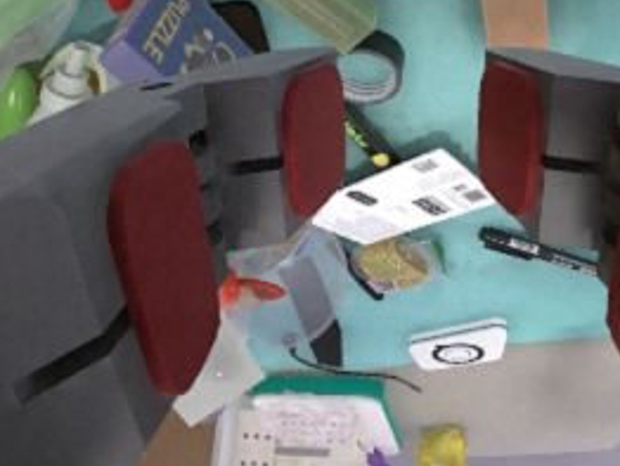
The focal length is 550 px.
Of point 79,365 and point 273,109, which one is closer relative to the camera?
point 79,365

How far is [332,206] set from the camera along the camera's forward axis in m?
0.341

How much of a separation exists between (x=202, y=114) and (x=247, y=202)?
0.073ft

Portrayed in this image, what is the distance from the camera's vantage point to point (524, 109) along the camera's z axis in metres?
0.098

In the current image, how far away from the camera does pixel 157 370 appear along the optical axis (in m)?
0.064

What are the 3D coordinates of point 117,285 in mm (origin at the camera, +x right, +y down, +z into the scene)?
(-21, 5, 59)

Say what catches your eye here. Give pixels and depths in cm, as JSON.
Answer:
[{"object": "white printed card", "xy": [429, 178], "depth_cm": 30.8}, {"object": "white power bank", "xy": [486, 346], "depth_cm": 50.9}]

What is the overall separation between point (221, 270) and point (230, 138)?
2.4 cm

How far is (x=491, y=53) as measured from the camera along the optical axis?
11.8 centimetres

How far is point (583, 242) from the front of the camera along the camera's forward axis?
0.099 meters

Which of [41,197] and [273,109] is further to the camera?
[273,109]

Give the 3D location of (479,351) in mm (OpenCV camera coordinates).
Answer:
(166, 117, 519)

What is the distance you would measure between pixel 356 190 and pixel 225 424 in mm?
454

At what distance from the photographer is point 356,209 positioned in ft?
1.125

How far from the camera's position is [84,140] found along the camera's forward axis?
0.060 metres

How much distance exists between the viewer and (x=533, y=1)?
0.207m

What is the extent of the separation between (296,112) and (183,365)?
0.055 m
